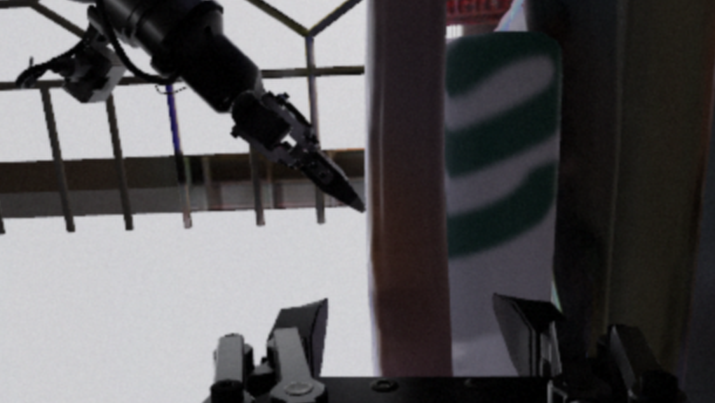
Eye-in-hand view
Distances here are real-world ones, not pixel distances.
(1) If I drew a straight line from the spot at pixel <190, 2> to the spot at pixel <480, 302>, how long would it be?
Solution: Roughly 13.3 in.
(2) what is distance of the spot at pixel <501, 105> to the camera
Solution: Roughly 9.8 in.
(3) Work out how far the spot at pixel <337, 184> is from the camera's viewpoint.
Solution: Roughly 20.7 in.
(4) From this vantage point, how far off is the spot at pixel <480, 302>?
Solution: Roughly 10.7 in.
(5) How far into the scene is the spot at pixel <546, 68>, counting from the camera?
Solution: Roughly 9.7 in.
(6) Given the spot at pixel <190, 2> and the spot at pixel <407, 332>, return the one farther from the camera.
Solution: The spot at pixel <190, 2>.
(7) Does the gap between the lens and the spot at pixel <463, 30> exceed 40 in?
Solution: No.
